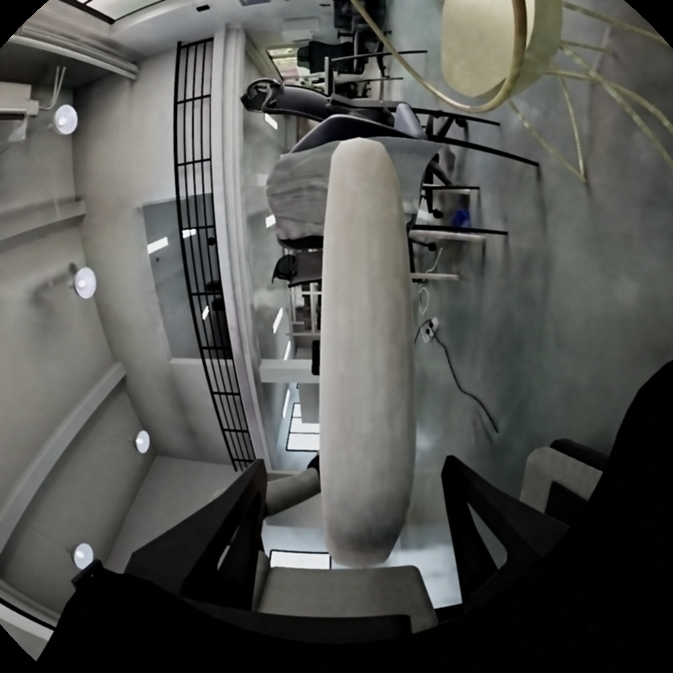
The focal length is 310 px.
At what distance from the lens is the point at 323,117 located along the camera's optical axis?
3.830ft

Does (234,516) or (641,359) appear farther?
(641,359)

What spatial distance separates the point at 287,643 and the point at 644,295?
0.781 m

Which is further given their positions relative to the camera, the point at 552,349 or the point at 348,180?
the point at 552,349

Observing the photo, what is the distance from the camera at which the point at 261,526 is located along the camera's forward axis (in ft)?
0.361

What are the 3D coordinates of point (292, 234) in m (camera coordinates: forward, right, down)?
(0.818, -0.123, -0.287)

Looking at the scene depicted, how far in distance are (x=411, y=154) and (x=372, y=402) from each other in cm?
79.9

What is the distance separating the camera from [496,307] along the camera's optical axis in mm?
1138

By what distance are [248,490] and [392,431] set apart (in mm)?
56

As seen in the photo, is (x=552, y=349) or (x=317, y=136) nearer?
(x=317, y=136)

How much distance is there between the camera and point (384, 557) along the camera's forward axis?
0.104 metres

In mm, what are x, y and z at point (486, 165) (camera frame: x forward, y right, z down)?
(1092, 663, -759)

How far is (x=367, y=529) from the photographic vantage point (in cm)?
9.2

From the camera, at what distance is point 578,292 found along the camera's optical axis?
0.646 metres

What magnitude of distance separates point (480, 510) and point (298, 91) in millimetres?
1711

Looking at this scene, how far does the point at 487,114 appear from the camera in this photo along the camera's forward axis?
3.183 feet

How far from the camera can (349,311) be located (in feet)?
0.349
